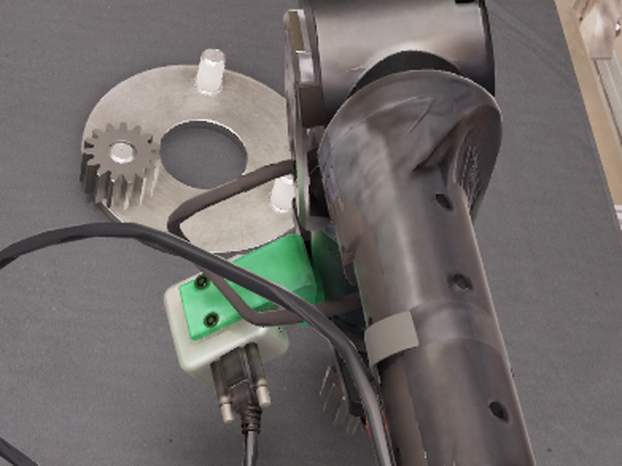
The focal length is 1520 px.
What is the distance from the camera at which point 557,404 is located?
826 mm

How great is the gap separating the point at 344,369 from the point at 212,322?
2.30 inches

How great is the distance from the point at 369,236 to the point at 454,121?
0.047 metres

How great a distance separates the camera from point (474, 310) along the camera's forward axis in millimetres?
446

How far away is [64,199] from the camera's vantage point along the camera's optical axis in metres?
0.844

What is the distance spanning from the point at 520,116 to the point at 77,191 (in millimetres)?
285

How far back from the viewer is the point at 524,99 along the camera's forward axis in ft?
3.144

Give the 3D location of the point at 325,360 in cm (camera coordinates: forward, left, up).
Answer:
(81.4, -0.8, -6.8)

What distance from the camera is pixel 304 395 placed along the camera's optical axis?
79.9 cm

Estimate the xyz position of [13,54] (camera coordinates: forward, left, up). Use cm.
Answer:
(89.9, 17.5, 10.5)

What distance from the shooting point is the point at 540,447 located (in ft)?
2.649

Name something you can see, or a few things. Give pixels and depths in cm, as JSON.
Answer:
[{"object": "silver gear", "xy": [105, 170], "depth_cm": 81.9}]

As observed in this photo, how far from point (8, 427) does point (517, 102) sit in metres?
0.386

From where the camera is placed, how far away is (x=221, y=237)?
2.753 feet

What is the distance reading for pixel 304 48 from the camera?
51.5 centimetres
